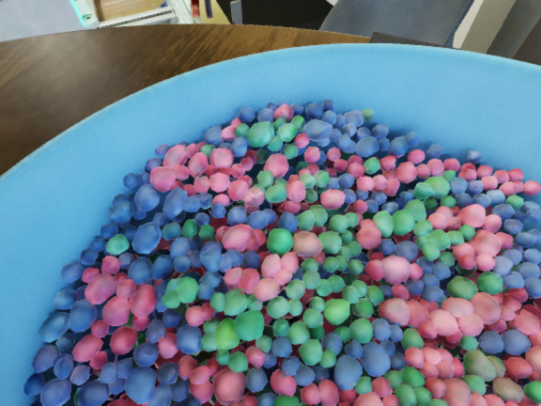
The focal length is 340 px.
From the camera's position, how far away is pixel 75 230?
0.249 feet

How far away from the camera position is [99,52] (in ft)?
0.66

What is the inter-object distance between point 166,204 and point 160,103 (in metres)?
0.03

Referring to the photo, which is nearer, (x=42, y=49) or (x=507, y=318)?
(x=507, y=318)

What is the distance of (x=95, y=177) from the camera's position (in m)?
0.08

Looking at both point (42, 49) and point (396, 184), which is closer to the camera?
point (396, 184)

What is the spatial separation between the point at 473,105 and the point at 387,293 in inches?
2.09

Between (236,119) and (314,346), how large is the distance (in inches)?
2.28

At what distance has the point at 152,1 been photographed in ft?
2.19

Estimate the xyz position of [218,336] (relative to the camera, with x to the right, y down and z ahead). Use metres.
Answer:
(-0.011, 0.028, 0.071)

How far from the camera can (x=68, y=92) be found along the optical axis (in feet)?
0.59

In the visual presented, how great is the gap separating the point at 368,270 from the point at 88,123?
7.4 centimetres

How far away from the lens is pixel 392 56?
8.8cm

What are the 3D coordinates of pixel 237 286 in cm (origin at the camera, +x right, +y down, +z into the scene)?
(-0.8, 1.8, 7.4)

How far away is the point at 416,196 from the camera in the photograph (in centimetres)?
9.1

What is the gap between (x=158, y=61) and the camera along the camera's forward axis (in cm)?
19.5

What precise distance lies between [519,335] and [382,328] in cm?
3.1

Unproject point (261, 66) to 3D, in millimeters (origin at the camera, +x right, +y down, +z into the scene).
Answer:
(-2, -35, 86)

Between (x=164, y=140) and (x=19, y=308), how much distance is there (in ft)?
0.16

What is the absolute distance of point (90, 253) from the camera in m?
0.08
